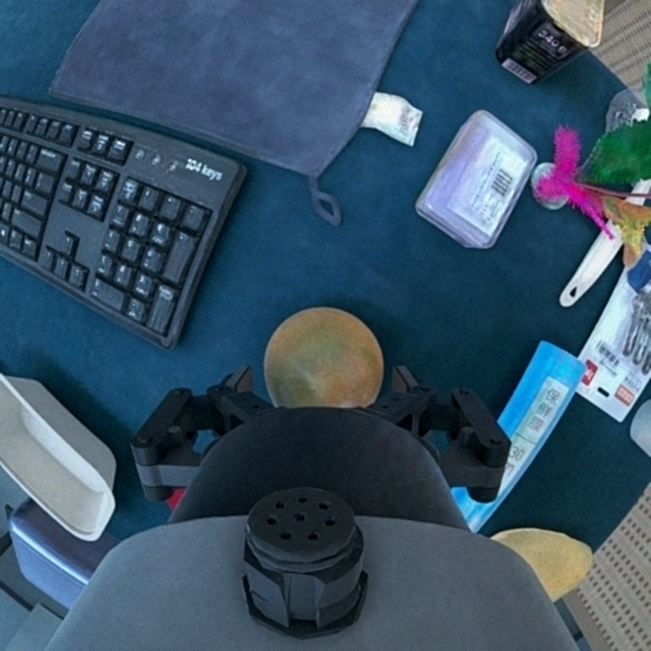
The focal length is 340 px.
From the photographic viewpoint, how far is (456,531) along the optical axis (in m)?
0.035

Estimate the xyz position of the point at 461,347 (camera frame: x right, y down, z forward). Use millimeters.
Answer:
(103, 16, 242)

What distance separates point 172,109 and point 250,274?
0.147 m

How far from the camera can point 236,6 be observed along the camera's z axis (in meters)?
0.184

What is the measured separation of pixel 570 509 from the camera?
0.280 meters

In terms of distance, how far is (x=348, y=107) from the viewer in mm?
205

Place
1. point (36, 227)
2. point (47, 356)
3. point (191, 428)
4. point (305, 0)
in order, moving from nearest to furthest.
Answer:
point (191, 428)
point (305, 0)
point (36, 227)
point (47, 356)

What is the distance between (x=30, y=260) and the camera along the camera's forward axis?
0.214 meters

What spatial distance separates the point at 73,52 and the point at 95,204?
0.629 ft

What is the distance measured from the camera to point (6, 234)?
205 millimetres

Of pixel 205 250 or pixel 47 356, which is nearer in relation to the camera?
pixel 205 250

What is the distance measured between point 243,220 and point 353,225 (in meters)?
0.076

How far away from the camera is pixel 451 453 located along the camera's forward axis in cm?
11.3

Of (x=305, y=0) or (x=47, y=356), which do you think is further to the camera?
(x=47, y=356)

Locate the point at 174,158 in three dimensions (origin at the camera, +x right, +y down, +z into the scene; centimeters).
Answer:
(-10.4, -11.4, 19.7)

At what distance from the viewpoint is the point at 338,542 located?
0.020 meters

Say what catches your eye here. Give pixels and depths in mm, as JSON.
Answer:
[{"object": "beige food container", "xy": [75, 459], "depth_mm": 270}, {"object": "black keyboard", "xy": [119, 214], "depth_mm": 202}, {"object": "colourful feather toy", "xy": [553, 184], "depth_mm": 185}, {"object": "clear box", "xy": [465, 198], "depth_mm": 190}]

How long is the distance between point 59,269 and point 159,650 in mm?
290
